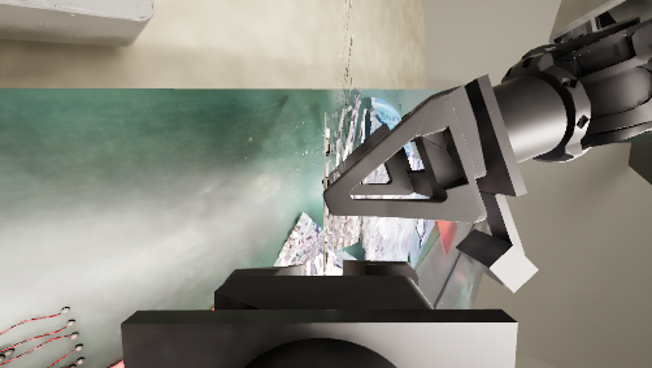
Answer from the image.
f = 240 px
Question: How much distance separates the camera from the spot at (85, 134)?
Answer: 172 millimetres.

Question: Depth estimate for the spot at (62, 111), please.
Answer: 163 millimetres.

Question: how far is it the spot at (374, 354) to the spot at (503, 91)
Answer: 172 millimetres.

Question: Which is further into the scene, the spot at (374, 354) or the spot at (563, 118)?
Answer: The spot at (563, 118).

Question: Distance between the spot at (85, 134) and the spot at (62, 111) please
Answer: 18 millimetres.

Question: How far does the camera sit from the spot at (503, 91)?
Answer: 156 millimetres.

Question: Find the depth of the spot at (514, 148).
Answer: 152 millimetres.

Question: What depth does the camera see the spot at (50, 236) at?
Answer: 161 millimetres.

